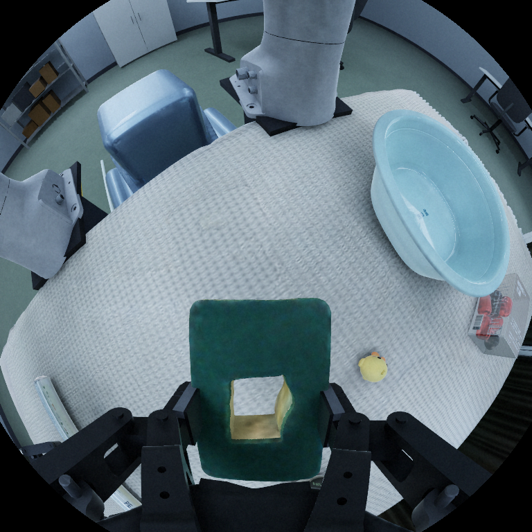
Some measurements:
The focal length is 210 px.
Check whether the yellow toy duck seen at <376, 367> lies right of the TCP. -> Yep
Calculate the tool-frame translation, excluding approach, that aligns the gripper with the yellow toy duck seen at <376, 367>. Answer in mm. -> 121 mm to the right / 40 mm down
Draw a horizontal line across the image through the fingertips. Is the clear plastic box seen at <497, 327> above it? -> Yep
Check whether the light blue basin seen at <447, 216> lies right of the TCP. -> Yep
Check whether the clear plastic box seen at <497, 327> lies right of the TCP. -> Yep
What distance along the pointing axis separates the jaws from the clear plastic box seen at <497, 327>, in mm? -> 60 mm
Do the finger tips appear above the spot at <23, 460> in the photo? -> Yep
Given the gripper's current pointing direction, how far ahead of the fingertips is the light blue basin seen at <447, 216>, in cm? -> 15.5 cm
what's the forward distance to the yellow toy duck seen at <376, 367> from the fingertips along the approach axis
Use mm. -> 85 mm
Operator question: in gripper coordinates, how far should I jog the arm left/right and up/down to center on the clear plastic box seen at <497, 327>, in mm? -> 333 mm to the right / 20 mm down
